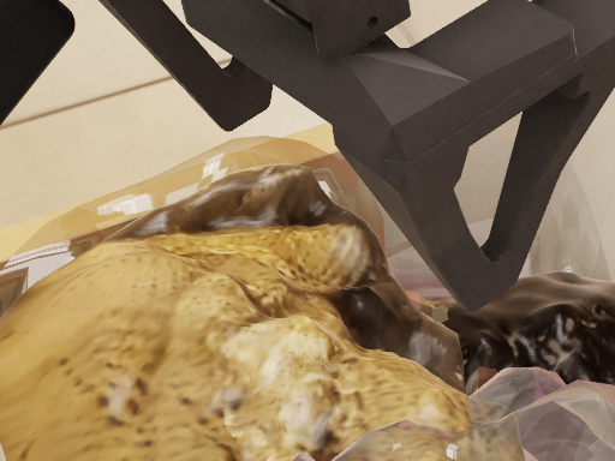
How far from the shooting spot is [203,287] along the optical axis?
565 millimetres

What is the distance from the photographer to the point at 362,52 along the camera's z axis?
0.335m

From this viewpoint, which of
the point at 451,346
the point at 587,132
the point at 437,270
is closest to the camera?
the point at 437,270

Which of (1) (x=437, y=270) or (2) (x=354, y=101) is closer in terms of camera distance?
(2) (x=354, y=101)

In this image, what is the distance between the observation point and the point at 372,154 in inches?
13.12

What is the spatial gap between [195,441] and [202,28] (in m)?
0.190

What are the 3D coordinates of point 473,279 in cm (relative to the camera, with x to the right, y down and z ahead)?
(3.6, 1.0, 39.0)

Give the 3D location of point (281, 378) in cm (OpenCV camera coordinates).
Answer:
(-0.8, 4.4, 53.3)

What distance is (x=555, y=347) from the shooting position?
0.598m

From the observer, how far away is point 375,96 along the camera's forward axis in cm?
32.7

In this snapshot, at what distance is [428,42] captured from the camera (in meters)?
0.346

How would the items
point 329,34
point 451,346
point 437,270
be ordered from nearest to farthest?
point 329,34
point 437,270
point 451,346

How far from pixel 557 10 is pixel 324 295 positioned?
244mm

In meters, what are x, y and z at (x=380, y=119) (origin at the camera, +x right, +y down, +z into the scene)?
(0.013, -0.020, 0.327)

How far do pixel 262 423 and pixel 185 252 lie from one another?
9.7 cm

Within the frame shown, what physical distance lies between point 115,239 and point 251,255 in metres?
0.050

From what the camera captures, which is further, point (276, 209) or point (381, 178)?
point (276, 209)

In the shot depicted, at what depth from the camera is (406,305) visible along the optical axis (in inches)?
23.70

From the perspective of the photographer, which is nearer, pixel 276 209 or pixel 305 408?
pixel 305 408

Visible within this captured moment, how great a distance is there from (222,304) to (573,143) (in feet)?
0.648

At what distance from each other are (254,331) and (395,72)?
22.4cm

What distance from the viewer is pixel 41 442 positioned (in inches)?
22.13

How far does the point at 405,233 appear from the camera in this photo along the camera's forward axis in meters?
0.372
